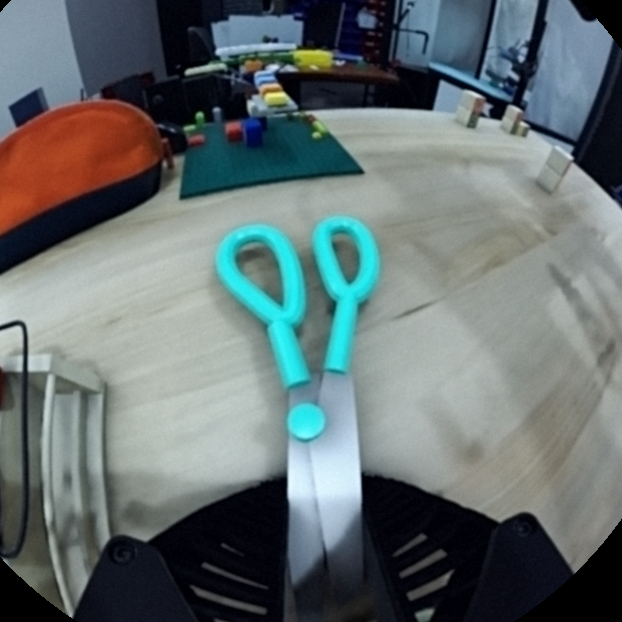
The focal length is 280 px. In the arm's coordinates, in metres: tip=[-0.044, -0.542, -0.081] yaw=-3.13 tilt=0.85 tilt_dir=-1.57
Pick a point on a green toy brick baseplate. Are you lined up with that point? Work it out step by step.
Green toy brick baseplate: at (257, 163)
Going straight down, the gripper lands at: (318, 475)
Gap right in the picture ~ -0.043 m
Gap up in the picture ~ 0.230 m
Picture right, in the arm's axes = (cos(yaw), sin(yaw)) = (cos(-3.13), sin(-3.13)) = (-1.000, -0.012)
Picture up, in the arm's axes = (-sin(yaw), cos(yaw)) = (0.012, -1.000)
Move = gap right * picture right + gap up * picture up = -0.043 * (-1.000, -0.012) + 0.230 * (0.012, -1.000) = (0.046, -0.229) m
Goal = tip + move = (-0.044, -0.542) + (0.046, -0.229) = (0.002, -0.771) m
Length of the move = sqrt(0.046**2 + (-0.229)**2) = 0.234 m
Lined up (within 0.02 m)? 0.234 >= 0.02, so no
